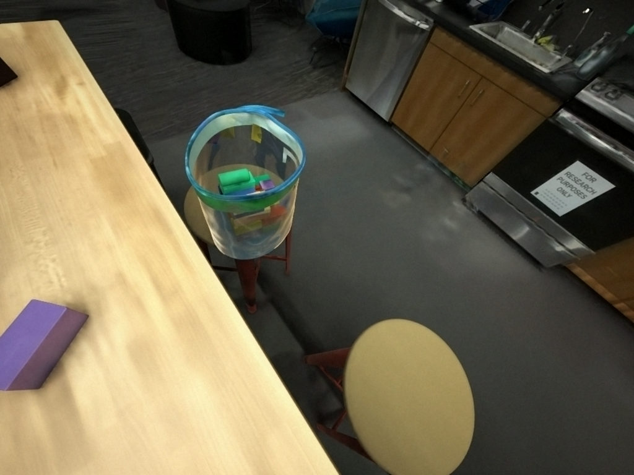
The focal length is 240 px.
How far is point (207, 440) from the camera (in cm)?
24.8
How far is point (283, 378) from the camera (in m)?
1.140
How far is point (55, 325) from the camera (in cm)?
24.4
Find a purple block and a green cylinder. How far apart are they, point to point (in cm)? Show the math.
Purple block: at (51, 331), depth ≈ 24.1 cm
Green cylinder: at (225, 180), depth ≈ 58.2 cm
Difference across the image ≈ 23.8 cm
Depth difference = 58.2 − 24.1 = 34.1 cm
Distance = √(difference across the image² + depth difference²) = √(23.8² + 34.1²) = 41.6 cm
